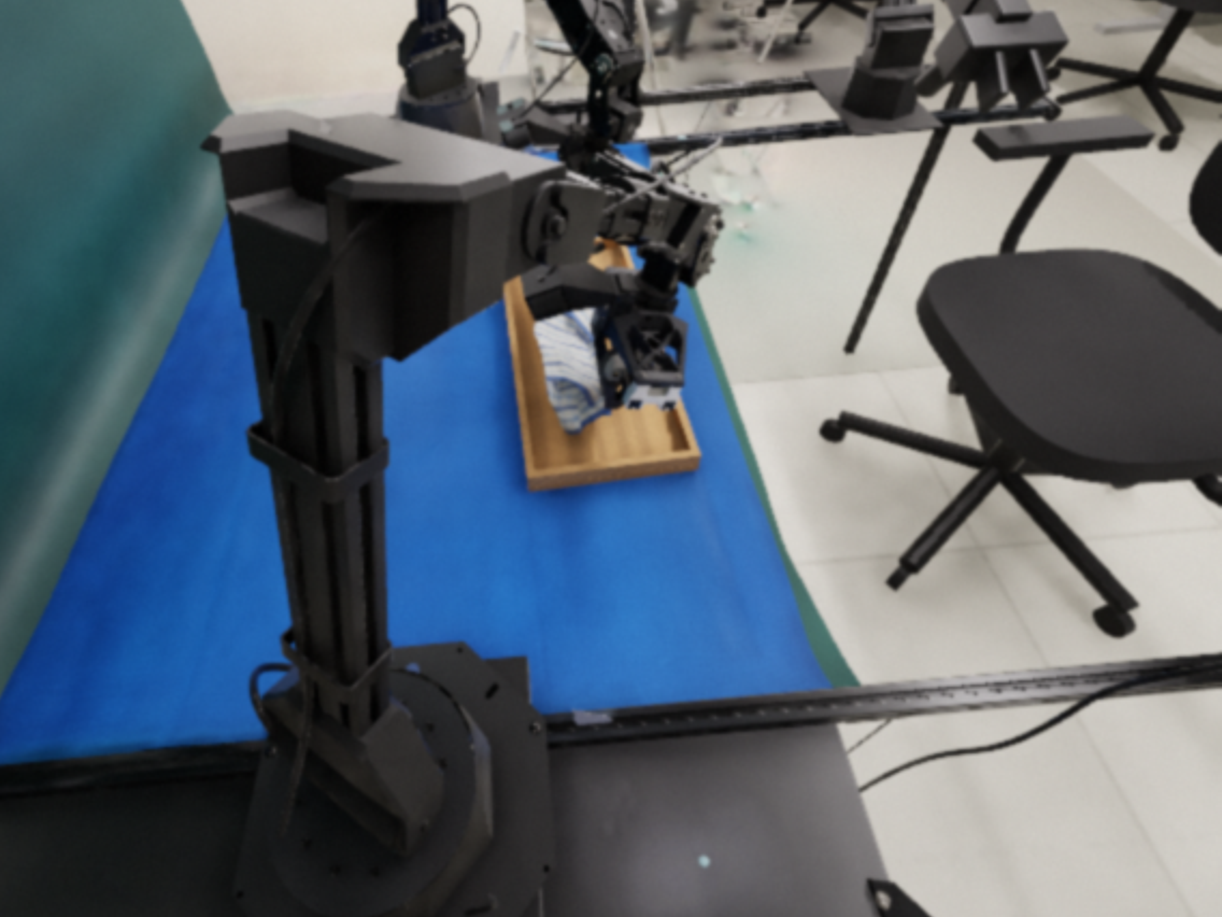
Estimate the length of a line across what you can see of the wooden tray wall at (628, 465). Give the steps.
Physical span ~ 16.1 cm
Endpoints: (527, 479), (692, 457)
Span in pixels = sqrt((692 - 527)**2 + (479 - 457)**2) = 166 px
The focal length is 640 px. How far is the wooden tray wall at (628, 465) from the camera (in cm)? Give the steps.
Distance from the camera = focal length * physical span / span in pixels = 640 * 16.1 / 166 = 62.1 cm
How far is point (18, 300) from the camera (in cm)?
64.9
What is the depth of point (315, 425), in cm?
21.1
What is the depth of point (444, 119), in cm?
98.1
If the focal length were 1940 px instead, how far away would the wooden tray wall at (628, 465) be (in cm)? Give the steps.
Distance from the camera = focal length * physical span / span in pixels = 1940 * 16.1 / 166 = 188.2 cm
